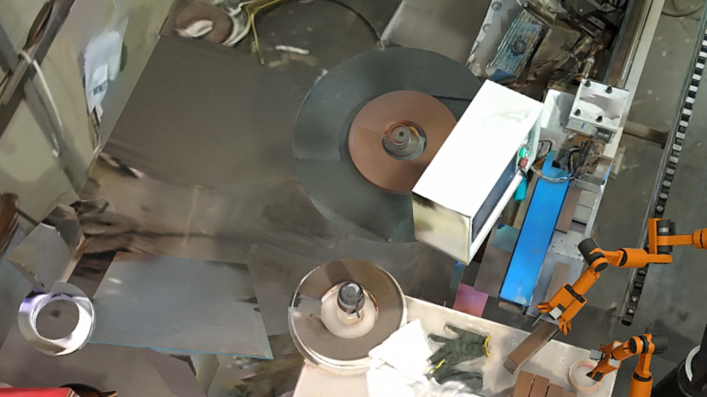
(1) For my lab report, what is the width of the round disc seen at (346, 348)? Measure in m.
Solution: 0.4 m
